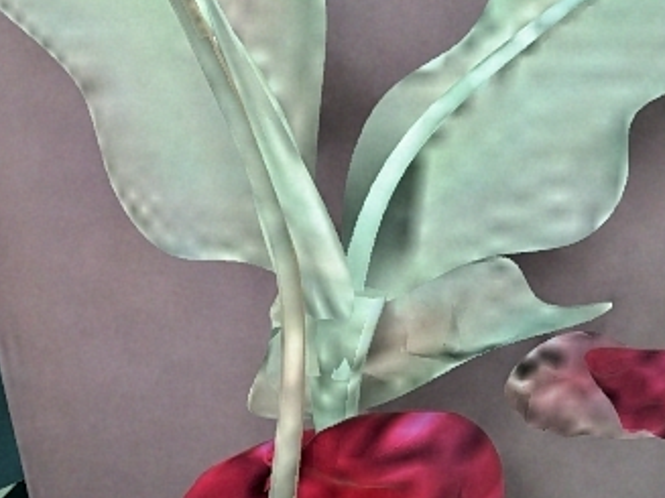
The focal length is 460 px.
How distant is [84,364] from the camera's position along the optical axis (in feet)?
0.499

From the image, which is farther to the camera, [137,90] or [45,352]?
[45,352]

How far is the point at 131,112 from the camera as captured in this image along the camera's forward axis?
92mm

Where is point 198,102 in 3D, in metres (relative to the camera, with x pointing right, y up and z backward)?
(-0.024, 0.027, -0.086)

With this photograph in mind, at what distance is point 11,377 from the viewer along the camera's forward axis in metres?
0.156

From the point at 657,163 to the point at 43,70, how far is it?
0.541 ft

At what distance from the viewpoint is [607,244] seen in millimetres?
123

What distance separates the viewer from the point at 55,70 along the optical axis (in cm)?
12.7

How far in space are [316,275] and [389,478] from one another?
0.110ft

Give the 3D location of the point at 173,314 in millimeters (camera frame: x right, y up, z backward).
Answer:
(-44, -18, -144)

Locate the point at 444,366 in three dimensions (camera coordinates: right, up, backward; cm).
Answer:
(2.2, -2.2, -8.8)

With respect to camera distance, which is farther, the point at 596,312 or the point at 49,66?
the point at 49,66

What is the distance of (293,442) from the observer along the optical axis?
0.077 metres

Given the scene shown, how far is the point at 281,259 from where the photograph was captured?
0.070 meters

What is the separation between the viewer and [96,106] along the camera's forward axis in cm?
9.5

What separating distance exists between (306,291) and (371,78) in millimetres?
67

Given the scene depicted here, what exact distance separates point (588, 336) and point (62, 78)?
14.2 cm

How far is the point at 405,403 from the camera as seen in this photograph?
144mm

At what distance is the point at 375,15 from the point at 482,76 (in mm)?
54

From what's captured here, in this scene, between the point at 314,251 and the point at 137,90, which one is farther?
the point at 137,90

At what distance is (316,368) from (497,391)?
0.269ft

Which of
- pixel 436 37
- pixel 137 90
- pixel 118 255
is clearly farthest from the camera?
pixel 118 255

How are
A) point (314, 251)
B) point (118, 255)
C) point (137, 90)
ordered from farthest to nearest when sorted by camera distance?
point (118, 255) > point (137, 90) > point (314, 251)
